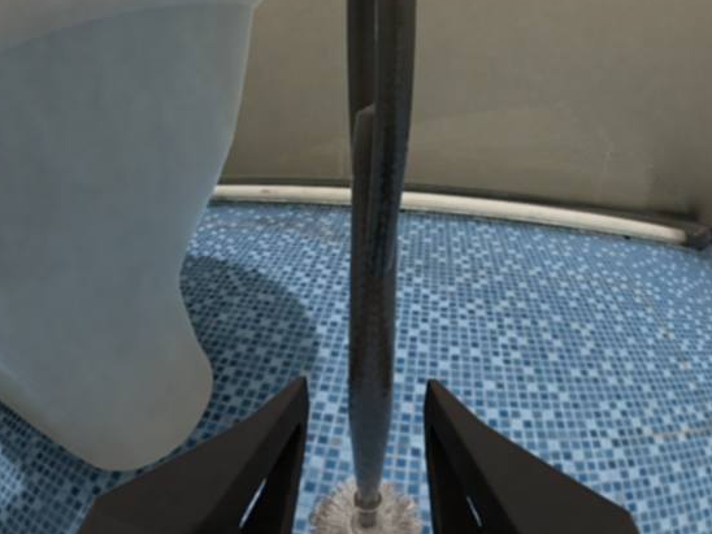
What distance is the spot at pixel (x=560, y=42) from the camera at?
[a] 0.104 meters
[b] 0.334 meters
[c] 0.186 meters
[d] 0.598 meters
[d]
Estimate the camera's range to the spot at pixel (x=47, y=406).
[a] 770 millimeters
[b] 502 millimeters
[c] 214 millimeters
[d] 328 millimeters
[c]
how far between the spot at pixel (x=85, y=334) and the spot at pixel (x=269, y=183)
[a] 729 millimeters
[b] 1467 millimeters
[a]
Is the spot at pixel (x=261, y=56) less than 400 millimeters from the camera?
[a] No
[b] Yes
[a]
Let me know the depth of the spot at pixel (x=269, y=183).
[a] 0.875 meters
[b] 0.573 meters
[a]
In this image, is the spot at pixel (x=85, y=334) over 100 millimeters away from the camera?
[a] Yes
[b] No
[a]
